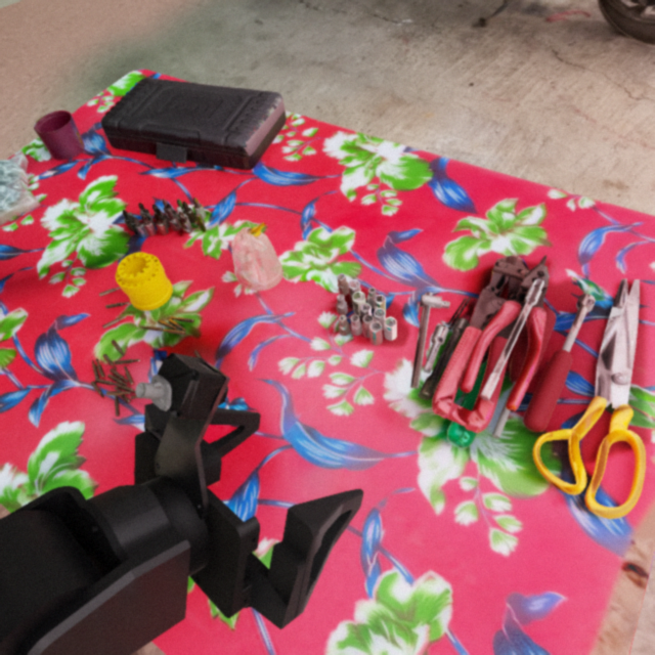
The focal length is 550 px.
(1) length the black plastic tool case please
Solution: 25.6 cm.
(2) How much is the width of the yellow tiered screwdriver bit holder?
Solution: 4.9 cm.
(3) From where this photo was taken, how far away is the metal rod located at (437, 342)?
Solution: 53.9 cm.
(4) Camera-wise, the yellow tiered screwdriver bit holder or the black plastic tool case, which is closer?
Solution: The yellow tiered screwdriver bit holder.
